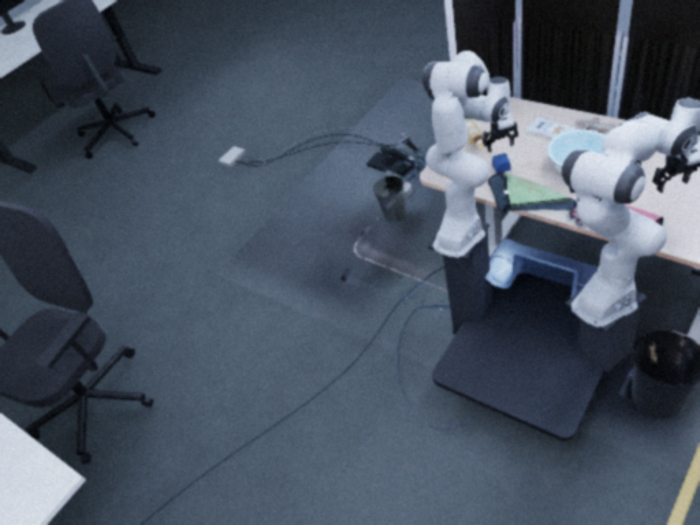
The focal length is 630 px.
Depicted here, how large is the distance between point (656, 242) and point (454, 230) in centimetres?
76.5

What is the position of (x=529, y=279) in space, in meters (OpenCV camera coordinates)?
(0.841, 0.080, 2.925)

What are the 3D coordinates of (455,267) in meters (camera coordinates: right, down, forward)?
(0.443, 0.020, 2.615)

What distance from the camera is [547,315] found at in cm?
277.3

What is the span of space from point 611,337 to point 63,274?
220.3 cm

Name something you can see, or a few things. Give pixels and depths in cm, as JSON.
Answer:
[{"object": "dark grey bucket", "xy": [388, 189], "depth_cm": 362.2}, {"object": "black box", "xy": [393, 163], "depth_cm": 395.4}, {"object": "black waste bin", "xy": [666, 367], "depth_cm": 259.4}]

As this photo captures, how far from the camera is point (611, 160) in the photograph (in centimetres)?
163.1

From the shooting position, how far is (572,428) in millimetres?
2403

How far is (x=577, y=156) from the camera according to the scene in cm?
168.0

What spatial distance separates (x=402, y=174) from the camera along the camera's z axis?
3.844m

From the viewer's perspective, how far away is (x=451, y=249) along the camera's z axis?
2438 millimetres

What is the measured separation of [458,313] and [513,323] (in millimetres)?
245

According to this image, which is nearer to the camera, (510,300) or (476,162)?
(476,162)

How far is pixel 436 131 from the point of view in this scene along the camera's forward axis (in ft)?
6.975

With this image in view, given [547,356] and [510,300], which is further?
[510,300]

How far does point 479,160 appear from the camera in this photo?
2.203 m

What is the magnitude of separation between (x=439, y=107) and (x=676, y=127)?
2.327ft

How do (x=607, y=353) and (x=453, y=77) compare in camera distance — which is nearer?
(x=453, y=77)
